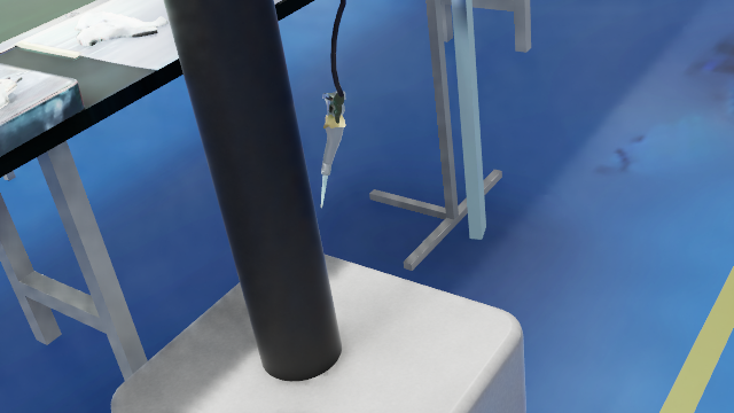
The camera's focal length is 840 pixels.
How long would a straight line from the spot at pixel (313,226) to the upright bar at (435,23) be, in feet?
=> 2.4 ft
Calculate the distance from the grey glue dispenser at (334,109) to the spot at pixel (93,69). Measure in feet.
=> 1.7 ft
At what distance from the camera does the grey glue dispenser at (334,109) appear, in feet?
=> 5.1 ft
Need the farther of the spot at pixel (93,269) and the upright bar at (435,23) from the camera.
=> the upright bar at (435,23)
